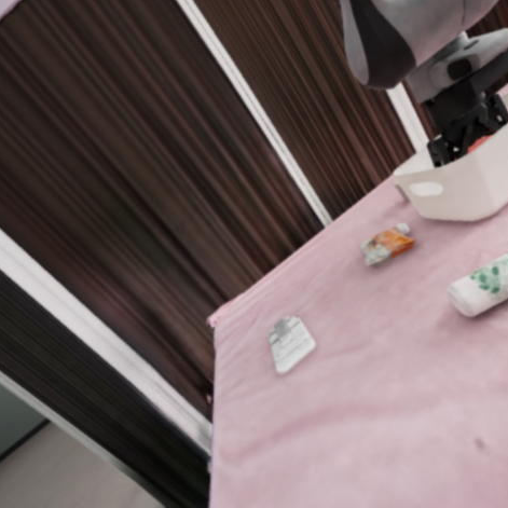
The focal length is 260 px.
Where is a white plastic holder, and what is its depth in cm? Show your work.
Location: (292, 341)
Edge pixels: (273, 352), (307, 331)
Apparent size = √((307 - 273)² + (352 - 331)²) = 40 px
True size ≈ 6.6 cm
Distance from the camera = focal length · true size / apparent size = 260 · 6.6 / 40 = 42.9 cm
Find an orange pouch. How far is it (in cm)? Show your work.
Location: (397, 245)
Edge pixels: (363, 257), (406, 236)
Apparent size = √((406 - 363)² + (257 - 236)²) = 48 px
True size ≈ 8.0 cm
Distance from the camera = focal length · true size / apparent size = 260 · 8.0 / 48 = 43.3 cm
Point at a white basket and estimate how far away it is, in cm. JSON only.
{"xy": [428, 188], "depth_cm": 51.9}
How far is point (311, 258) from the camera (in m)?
0.706
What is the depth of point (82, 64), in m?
0.691
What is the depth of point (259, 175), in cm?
80.2
